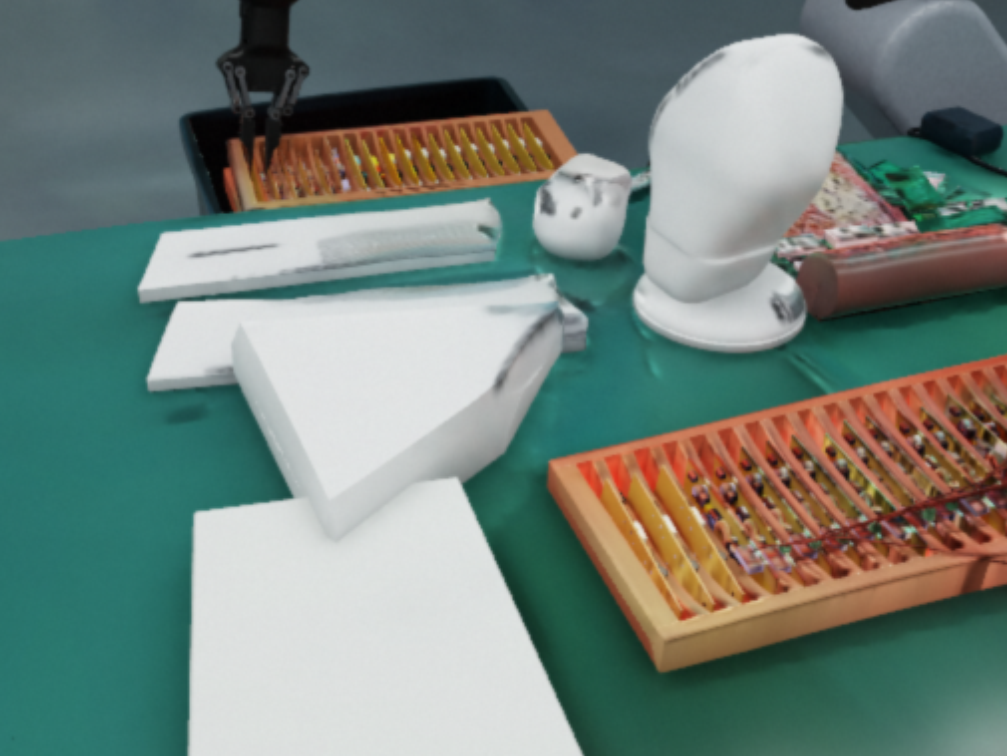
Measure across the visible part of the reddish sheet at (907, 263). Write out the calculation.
True size ~ 5.2 cm
Edges: (902, 235), (915, 304)
Apparent size = sqrt((915 - 902)**2 + (304 - 235)**2) = 70 px
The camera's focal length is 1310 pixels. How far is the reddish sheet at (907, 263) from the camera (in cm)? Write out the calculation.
Depth = focal length * true size / apparent size = 1310 * 5.2 / 70 = 97.3 cm
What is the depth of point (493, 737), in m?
0.569
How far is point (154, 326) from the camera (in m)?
0.901
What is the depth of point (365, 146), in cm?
145.1
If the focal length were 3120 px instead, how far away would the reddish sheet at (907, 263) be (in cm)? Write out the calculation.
Depth = focal length * true size / apparent size = 3120 * 5.2 / 70 = 231.8 cm
